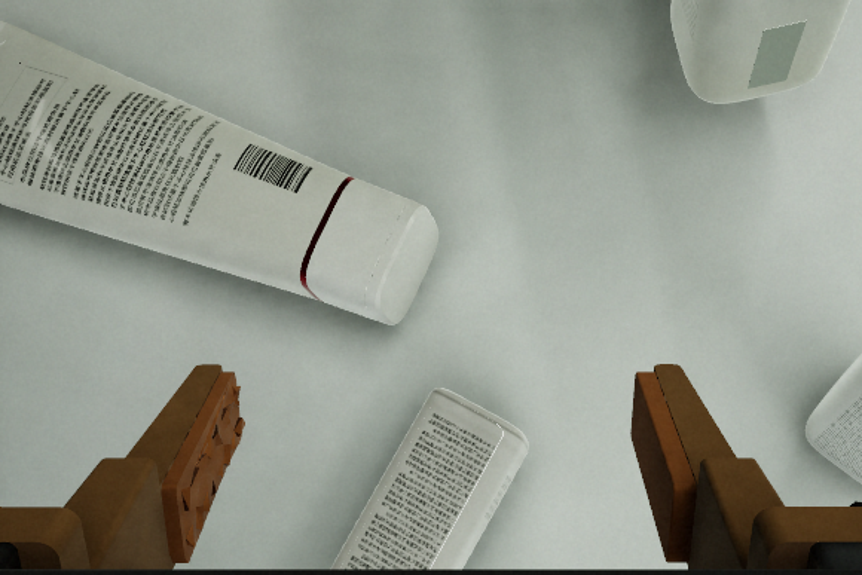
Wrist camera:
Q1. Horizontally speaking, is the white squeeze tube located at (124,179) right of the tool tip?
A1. No.

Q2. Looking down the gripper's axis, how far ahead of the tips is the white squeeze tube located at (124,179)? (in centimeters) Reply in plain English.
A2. Something like 15 cm.

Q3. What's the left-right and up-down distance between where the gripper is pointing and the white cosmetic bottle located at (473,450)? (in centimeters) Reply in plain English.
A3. 1 cm right and 6 cm down.

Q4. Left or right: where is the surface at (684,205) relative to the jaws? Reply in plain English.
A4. That's right.

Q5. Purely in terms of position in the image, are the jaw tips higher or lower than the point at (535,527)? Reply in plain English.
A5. In the image, the jaw tips appear higher than the point at (535,527).

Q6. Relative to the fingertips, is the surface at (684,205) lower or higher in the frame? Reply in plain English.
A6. The surface at (684,205) is higher in the frame.

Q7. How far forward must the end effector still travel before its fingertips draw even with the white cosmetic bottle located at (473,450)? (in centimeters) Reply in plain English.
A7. Close to 8 cm.

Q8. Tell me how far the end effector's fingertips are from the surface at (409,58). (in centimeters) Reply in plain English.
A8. Approximately 20 cm.

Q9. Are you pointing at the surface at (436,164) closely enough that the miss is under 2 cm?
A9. Yes.

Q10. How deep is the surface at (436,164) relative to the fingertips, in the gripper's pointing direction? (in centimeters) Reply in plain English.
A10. 17 cm along the approach axis.

